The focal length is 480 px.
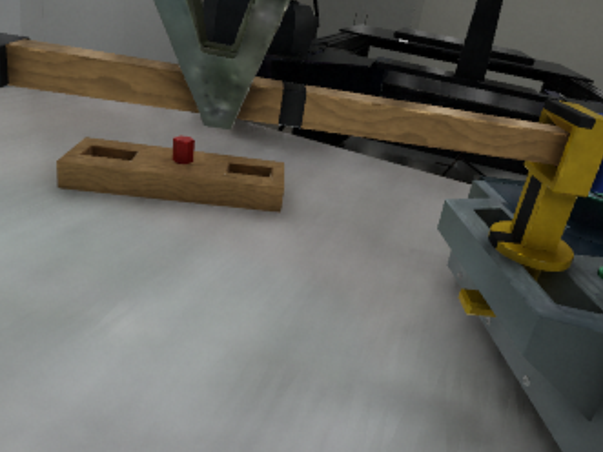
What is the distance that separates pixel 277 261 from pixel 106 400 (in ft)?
0.52

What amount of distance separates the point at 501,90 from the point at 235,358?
1.865 ft

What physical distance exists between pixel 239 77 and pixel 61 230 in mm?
252

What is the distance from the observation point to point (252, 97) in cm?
19.9

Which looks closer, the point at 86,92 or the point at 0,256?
the point at 86,92

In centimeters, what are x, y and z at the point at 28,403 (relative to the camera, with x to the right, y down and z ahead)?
(-12.4, 7.9, 24.5)

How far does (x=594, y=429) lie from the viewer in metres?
0.21

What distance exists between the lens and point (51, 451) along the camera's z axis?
8.90 inches

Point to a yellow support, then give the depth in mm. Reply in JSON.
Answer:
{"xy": [549, 212], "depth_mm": 232}

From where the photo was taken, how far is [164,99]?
0.20 meters

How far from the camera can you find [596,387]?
20.8 cm

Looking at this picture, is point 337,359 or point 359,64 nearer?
point 337,359

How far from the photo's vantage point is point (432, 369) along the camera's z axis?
0.969 ft

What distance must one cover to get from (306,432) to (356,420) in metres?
0.03

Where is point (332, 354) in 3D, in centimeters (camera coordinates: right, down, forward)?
(2.0, 7.5, 29.6)

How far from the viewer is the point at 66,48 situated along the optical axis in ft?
0.65

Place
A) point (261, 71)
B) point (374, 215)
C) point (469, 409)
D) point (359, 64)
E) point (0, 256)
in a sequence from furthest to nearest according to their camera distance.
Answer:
point (359, 64) → point (261, 71) → point (374, 215) → point (0, 256) → point (469, 409)

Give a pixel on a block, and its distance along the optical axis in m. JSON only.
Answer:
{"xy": [108, 170], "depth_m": 0.423}

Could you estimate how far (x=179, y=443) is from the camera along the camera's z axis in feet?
0.77
